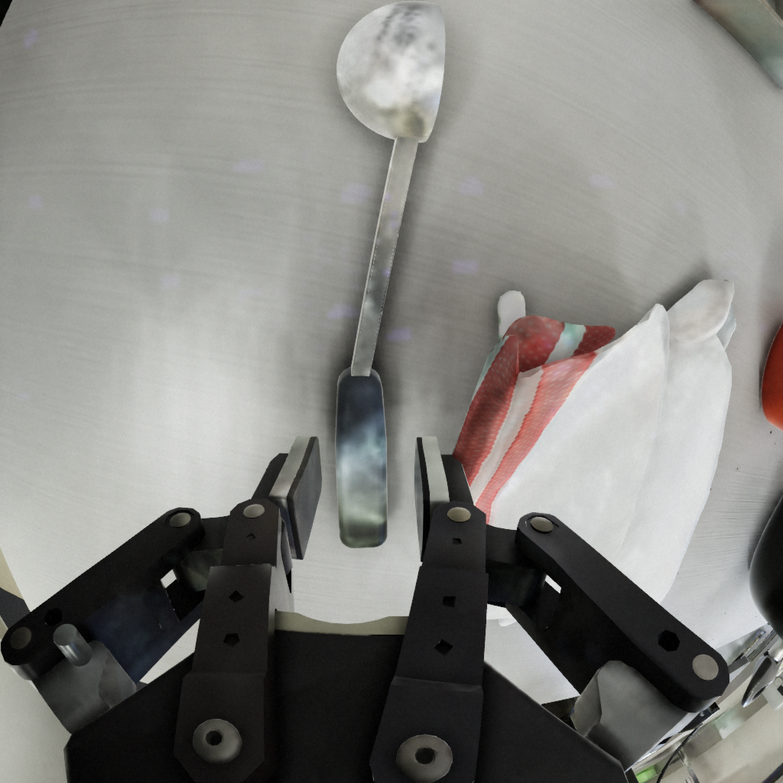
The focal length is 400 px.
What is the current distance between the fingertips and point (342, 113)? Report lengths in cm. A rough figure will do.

12 centimeters.

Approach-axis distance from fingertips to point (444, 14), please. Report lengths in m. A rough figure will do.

0.02 meters.

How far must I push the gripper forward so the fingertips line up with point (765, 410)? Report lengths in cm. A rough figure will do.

4 centimeters.

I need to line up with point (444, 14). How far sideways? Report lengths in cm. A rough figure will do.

Right by 3 centimeters.

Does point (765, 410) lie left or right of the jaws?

Right.

